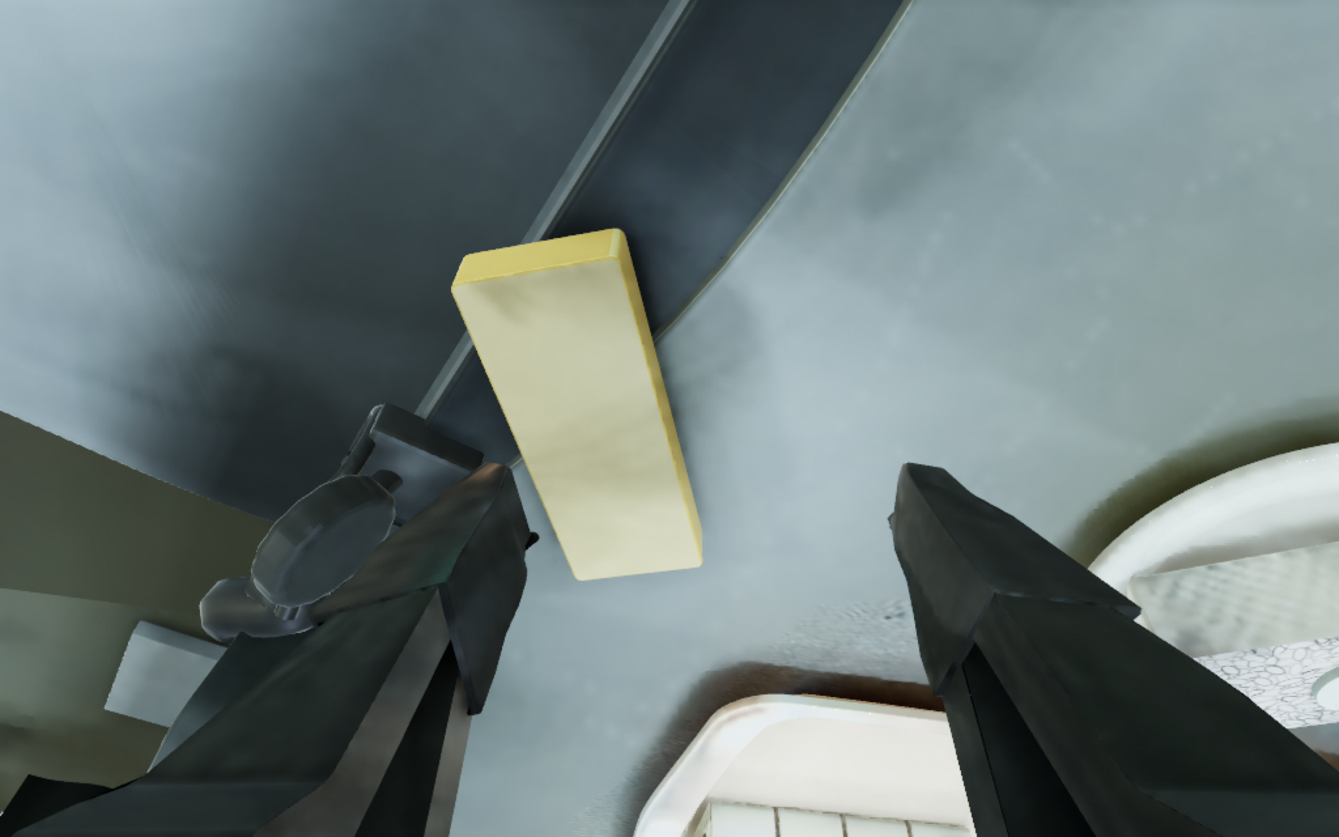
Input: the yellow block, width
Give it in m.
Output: 0.030 m.
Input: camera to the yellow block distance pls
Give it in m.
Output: 0.168 m.
